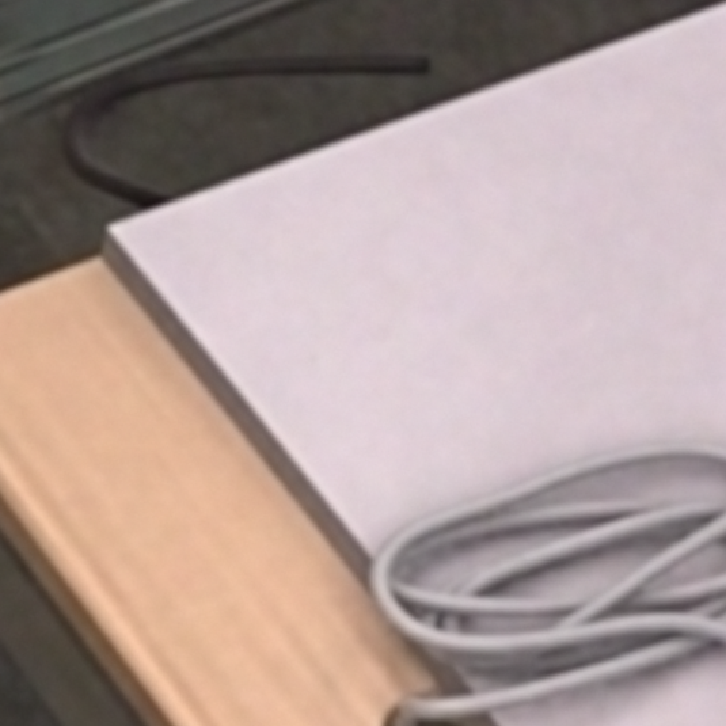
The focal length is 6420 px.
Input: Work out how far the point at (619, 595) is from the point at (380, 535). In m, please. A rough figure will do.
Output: 0.1 metres
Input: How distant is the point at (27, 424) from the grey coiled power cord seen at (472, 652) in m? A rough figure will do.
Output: 0.2 metres
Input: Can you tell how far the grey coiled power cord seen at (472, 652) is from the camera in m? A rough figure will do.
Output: 2.2 metres
